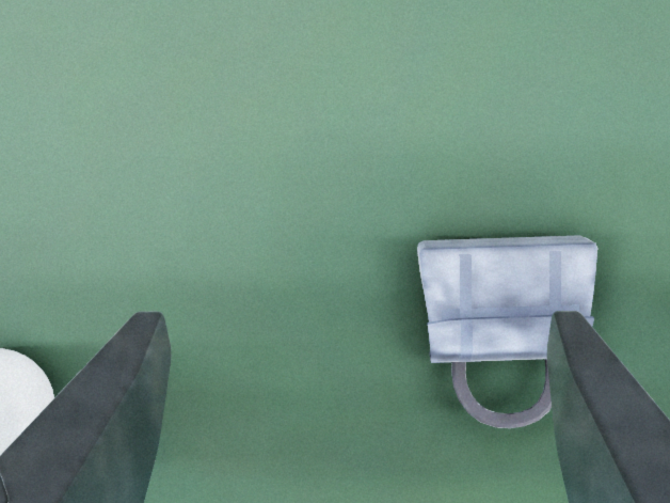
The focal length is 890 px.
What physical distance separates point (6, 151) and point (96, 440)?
0.151 metres

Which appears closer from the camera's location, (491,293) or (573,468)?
(573,468)

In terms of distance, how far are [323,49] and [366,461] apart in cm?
11.5

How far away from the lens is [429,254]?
227 millimetres

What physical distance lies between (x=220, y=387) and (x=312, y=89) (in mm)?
86

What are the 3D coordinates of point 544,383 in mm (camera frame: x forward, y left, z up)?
(239, -56, -35)

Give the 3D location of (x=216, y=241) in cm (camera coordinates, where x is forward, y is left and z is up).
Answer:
(24.7, 3.2, 0.3)

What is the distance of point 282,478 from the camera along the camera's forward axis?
255 millimetres

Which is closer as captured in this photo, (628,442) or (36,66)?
(628,442)

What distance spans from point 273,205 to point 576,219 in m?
0.083

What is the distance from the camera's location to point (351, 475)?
0.834 ft

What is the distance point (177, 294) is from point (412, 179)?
0.072 meters

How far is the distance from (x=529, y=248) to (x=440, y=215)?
2.9 centimetres

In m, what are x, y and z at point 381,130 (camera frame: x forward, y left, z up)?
(0.241, -0.013, 0.033)

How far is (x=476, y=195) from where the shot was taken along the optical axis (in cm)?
24.2

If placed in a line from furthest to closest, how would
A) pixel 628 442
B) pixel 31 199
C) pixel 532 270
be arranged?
pixel 31 199
pixel 532 270
pixel 628 442

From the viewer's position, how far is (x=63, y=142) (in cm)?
24.6

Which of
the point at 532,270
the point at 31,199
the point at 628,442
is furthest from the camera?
the point at 31,199

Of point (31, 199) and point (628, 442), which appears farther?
point (31, 199)

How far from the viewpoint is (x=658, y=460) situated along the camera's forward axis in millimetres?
109

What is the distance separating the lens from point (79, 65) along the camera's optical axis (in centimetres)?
24.3

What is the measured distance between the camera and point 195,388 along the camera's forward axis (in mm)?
253

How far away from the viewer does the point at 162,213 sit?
0.247 m
